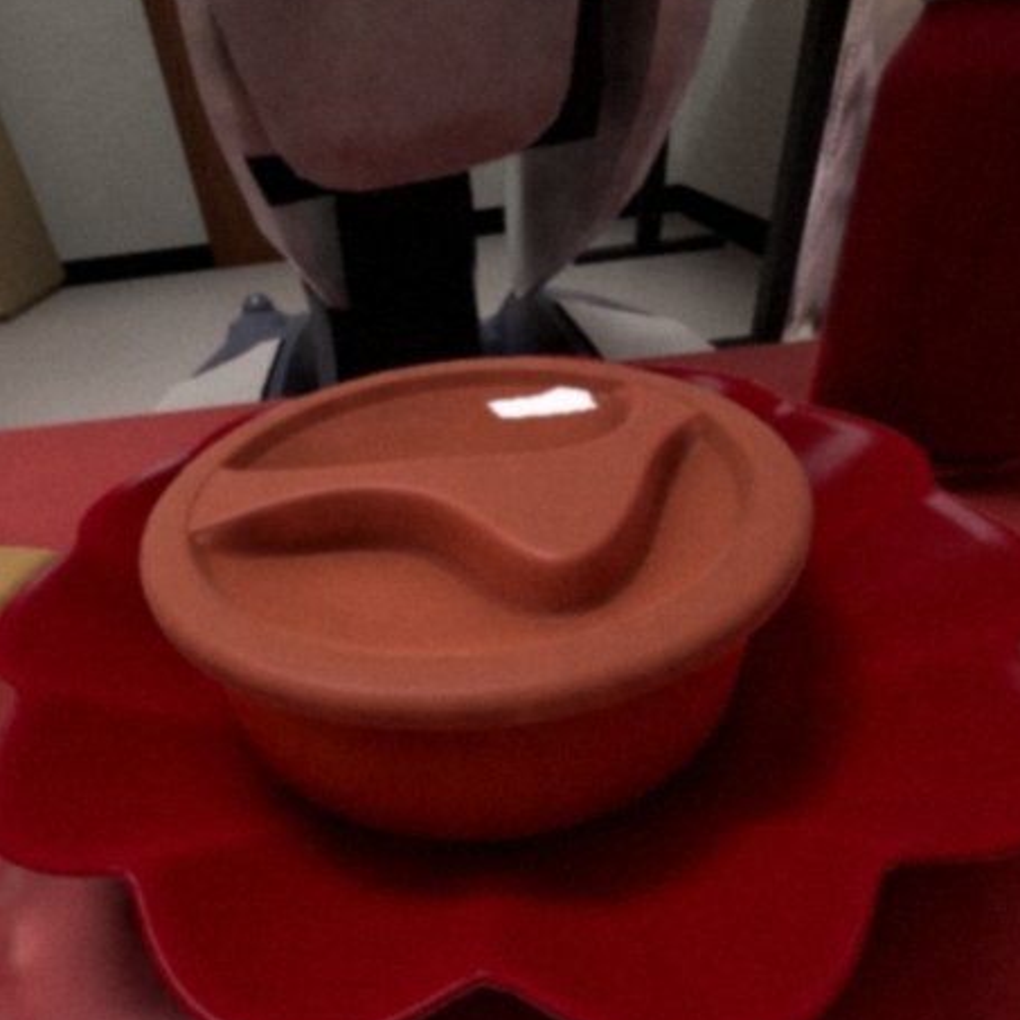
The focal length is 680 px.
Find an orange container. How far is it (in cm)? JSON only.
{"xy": [381, 577], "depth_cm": 13.0}
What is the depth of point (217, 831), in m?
0.109
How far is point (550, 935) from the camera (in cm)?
8.6
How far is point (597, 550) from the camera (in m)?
0.109
